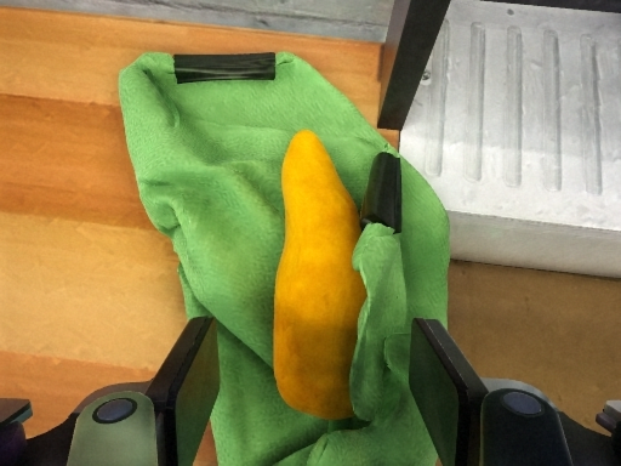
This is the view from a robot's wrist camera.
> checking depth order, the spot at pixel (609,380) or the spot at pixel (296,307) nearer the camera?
The spot at pixel (296,307)
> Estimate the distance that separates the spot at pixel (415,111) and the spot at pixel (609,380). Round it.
21 centimeters
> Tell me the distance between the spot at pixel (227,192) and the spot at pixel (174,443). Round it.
10 centimeters
